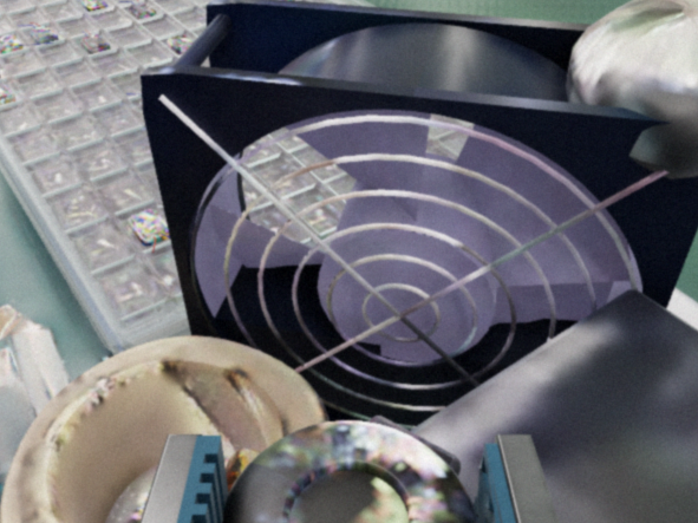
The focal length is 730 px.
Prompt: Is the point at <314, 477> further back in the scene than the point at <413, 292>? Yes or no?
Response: no

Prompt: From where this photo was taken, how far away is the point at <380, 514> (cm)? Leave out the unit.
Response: 12.4

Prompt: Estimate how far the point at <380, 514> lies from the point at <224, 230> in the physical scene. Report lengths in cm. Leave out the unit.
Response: 15.0

